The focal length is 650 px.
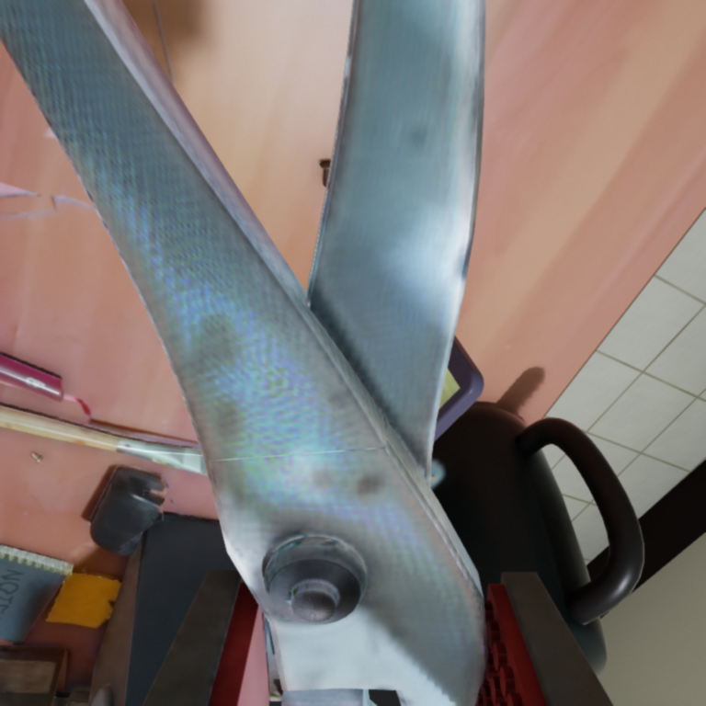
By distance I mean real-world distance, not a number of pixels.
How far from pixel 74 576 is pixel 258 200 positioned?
1.021 feet

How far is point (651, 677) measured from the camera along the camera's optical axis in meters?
1.666

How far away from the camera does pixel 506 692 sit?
73 millimetres

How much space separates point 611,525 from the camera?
319 millimetres

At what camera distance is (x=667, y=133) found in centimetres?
33.9

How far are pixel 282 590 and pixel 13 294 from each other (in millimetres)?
312

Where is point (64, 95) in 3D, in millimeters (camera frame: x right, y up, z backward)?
(-23, 20, -51)

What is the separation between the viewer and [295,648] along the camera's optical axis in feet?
0.265

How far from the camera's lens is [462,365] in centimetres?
31.4

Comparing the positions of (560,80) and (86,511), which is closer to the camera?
(560,80)

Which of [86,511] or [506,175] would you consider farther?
[86,511]

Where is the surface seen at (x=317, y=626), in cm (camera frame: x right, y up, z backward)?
(-0.4, -3.3, -7.9)

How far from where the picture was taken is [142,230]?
2.19 inches

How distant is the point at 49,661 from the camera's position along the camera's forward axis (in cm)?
50.8

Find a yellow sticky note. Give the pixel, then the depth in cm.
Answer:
(86, 595), 47.4 cm

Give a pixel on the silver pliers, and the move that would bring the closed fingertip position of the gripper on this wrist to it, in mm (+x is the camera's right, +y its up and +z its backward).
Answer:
(356, 581), offset (-2, 16, 17)

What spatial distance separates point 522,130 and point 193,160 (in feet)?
0.999

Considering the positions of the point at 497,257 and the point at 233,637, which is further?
the point at 497,257

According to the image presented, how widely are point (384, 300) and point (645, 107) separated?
0.328 m

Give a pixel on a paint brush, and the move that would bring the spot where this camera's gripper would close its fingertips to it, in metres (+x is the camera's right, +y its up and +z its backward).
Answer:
(176,458), offset (-0.113, -0.024, -0.316)
